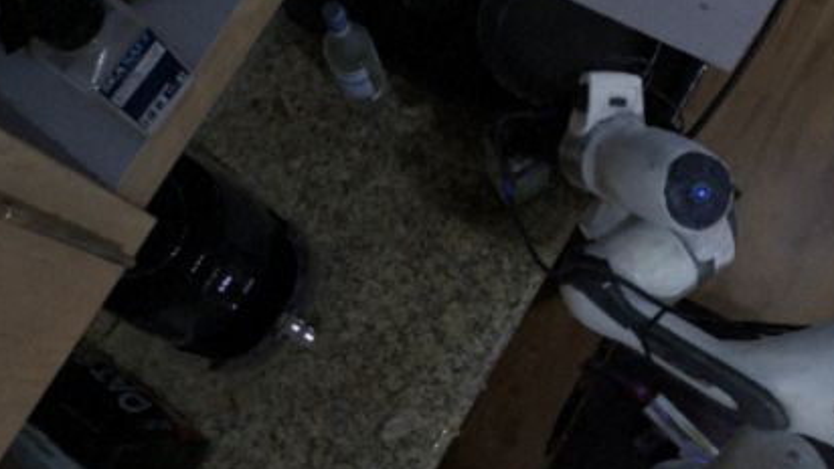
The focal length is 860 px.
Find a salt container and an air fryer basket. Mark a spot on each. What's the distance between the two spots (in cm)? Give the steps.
Salt container: at (154, 77), depth ≈ 71.7 cm
Air fryer basket: at (296, 330), depth ≈ 120.0 cm
Offset in the image plane ≈ 31.0 cm
Depth offset = 120.0 - 71.7 = 48.3 cm
Distance = sqrt(offset in the image plane^2 + depth offset^2) = sqrt(31.0^2 + 48.3^2) = 57.4 cm
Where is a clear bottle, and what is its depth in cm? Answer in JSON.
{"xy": [365, 85], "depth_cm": 133.5}
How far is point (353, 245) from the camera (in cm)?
138.8
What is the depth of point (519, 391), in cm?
216.1
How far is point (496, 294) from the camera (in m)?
1.326
